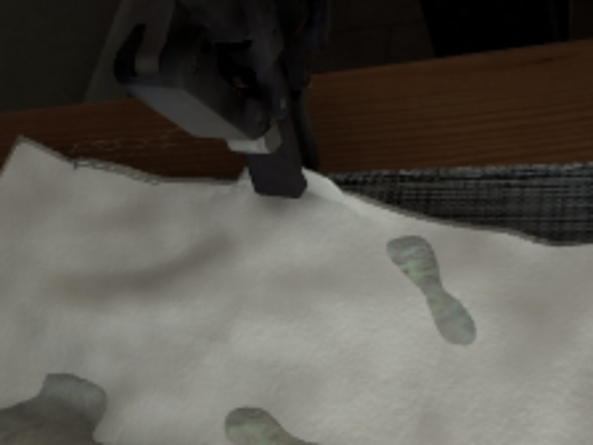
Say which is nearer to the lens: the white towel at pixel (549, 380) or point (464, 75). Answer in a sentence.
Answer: Between point (464, 75) and the white towel at pixel (549, 380), the nearer to the camera turns out to be the white towel at pixel (549, 380).
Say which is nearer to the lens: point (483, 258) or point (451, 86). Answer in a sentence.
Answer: Between point (451, 86) and point (483, 258), the nearer to the camera turns out to be point (483, 258).
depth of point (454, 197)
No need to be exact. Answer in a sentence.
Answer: From the viewpoint of this photo, point (454, 197) is 45 cm away.
